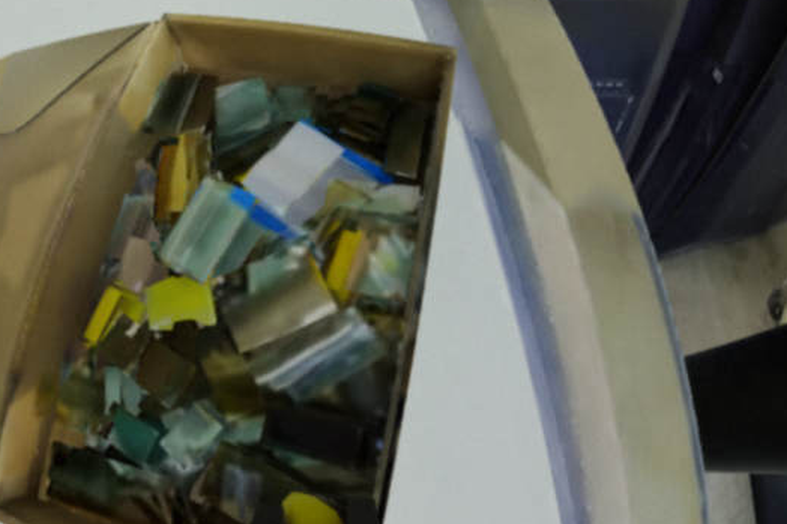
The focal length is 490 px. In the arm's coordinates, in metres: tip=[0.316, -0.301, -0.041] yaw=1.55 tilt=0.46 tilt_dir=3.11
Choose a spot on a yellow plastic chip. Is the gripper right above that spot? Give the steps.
Yellow plastic chip: at (176, 292)
Where the gripper would land: (323, 498)
Offset right in the picture: about -0.061 m
Offset up in the picture: about 0.077 m
Picture right, in the arm's axes = (cos(yaw), sin(yaw)) = (cos(1.55), sin(1.55)) = (0.021, 1.000)
Picture up, in the arm's axes = (-sin(yaw), cos(yaw)) = (-1.000, 0.021)
Move = offset right * picture right + offset up * picture up = -0.061 * (0.021, 1.000) + 0.077 * (-1.000, 0.021) = (-0.078, -0.059) m
Goal = tip + move = (0.316, -0.301) + (-0.078, -0.059) = (0.238, -0.360) m
Length of the move = sqrt((-0.078)^2 + (-0.059)^2) = 0.098 m
Lined up (within 0.02 m)? 0.098 >= 0.02, so no
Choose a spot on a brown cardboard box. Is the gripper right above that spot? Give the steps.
Brown cardboard box: at (26, 243)
Where the gripper would land: (323, 498)
Offset right in the picture: about -0.126 m
Offset up in the picture: about 0.088 m
Picture right, in the arm's axes = (cos(yaw), sin(yaw)) = (cos(1.55), sin(1.55)) = (0.021, 1.000)
Picture up, in the arm's axes = (-sin(yaw), cos(yaw)) = (-1.000, 0.021)
Move = offset right * picture right + offset up * picture up = -0.126 * (0.021, 1.000) + 0.088 * (-1.000, 0.021) = (-0.091, -0.124) m
Goal = tip + move = (0.316, -0.301) + (-0.091, -0.124) = (0.225, -0.425) m
Length of the move = sqrt((-0.091)^2 + (-0.124)^2) = 0.154 m
Lined up (within 0.02 m)? 0.154 >= 0.02, so no
